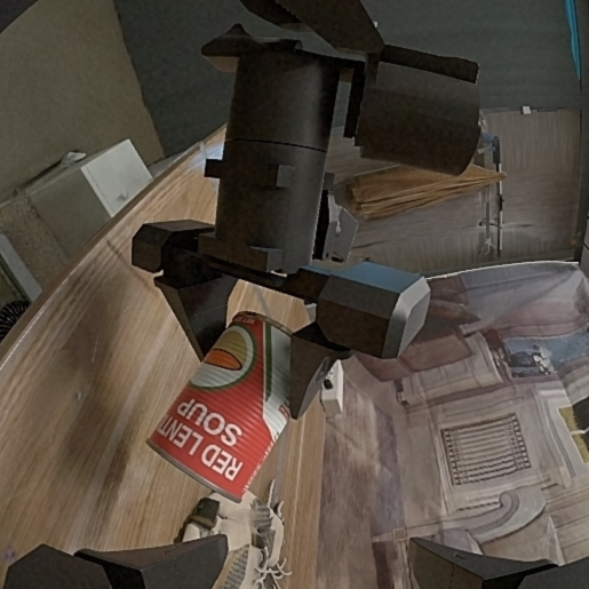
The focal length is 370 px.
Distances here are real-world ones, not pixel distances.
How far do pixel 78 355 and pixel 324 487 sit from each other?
720 millimetres

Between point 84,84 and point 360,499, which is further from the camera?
point 84,84

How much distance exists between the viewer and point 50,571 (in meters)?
0.071

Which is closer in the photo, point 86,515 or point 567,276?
point 86,515

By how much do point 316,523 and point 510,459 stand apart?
45.0 centimetres

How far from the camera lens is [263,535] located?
0.402 meters

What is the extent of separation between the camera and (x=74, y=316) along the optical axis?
24.4 centimetres

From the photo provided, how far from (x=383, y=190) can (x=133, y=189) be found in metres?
1.205

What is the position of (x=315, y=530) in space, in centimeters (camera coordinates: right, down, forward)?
(3.3, 50.4, 68.1)

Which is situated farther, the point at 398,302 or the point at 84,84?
the point at 84,84

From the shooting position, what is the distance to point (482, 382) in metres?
0.816

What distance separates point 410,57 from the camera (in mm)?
152

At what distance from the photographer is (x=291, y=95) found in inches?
6.19

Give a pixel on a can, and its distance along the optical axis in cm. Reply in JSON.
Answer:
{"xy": [235, 375], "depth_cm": 20.0}

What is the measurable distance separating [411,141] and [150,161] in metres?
1.891

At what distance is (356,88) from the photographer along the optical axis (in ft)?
0.529

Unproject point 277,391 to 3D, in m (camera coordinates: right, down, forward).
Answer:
(-0.010, 0.055, 0.205)

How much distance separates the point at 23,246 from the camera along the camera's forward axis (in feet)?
3.241
